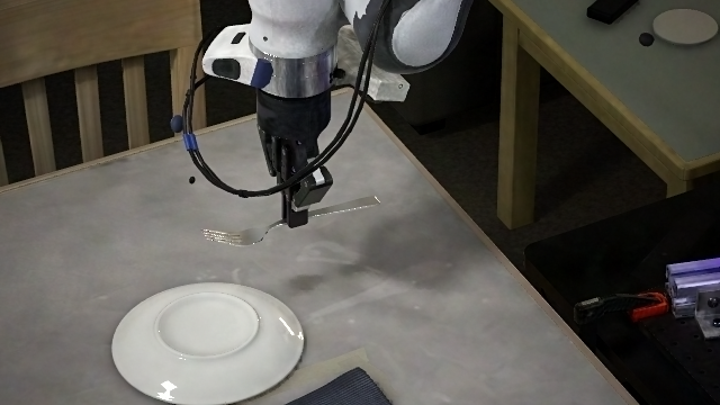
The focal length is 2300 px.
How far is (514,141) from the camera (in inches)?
144.14

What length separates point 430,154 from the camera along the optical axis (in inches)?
155.35

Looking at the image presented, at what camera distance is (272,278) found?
8.065 feet

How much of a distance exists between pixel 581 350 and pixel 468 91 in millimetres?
1605

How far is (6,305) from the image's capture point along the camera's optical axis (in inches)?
95.62

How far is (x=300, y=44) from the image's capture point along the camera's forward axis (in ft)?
7.30

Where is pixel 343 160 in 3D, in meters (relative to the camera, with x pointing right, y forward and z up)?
(-0.019, 2.631, 0.048)

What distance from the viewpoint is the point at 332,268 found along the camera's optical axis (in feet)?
8.11

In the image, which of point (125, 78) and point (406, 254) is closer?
point (406, 254)

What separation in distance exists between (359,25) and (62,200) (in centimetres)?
55.2

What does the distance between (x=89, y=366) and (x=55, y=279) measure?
0.497 feet

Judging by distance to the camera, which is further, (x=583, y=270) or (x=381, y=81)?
(x=583, y=270)

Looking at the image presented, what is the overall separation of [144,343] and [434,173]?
5.279 feet

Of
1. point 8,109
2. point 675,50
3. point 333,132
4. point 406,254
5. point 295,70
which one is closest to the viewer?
point 295,70

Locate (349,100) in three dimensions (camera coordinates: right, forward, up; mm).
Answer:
(-13, 2729, 121)

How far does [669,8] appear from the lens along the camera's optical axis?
11.407 ft

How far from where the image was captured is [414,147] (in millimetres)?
3963
